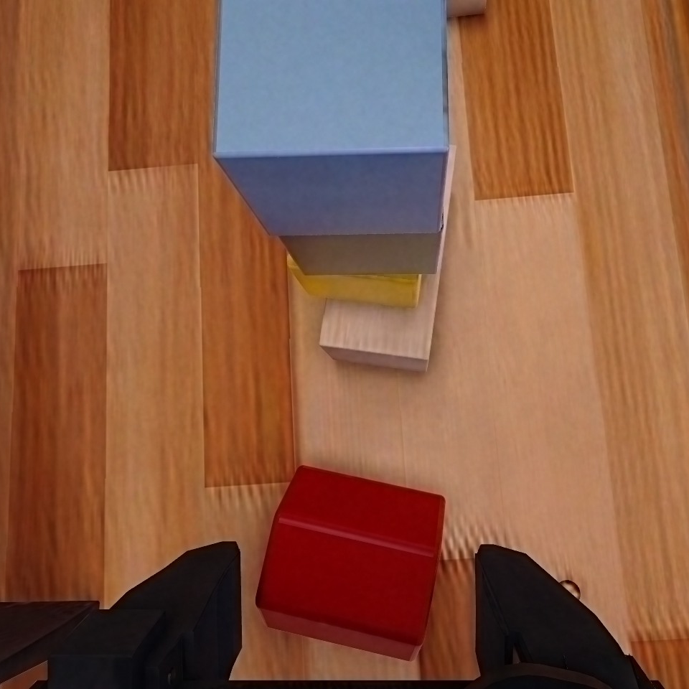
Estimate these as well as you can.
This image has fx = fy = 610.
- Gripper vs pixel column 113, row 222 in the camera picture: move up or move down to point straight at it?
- Seen from the hand camera, aiming at pixel column 113, row 222 calls for a shift up.
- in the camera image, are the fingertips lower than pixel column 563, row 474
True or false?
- True.
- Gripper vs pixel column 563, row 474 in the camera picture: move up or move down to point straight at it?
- Seen from the hand camera, aiming at pixel column 563, row 474 calls for a shift up.
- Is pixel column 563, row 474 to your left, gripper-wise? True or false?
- false
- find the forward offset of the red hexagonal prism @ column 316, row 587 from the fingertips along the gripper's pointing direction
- Along the tool axis, the red hexagonal prism @ column 316, row 587 sits beyond the tool tip by 0.5cm.
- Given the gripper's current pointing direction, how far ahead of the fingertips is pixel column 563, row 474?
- Along where the gripper points, the separation between its tips and pixel column 563, row 474 is 4.5cm.
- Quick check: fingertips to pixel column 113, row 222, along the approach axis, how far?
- The axial distance from the jaws to pixel column 113, row 222 is 7.1cm.
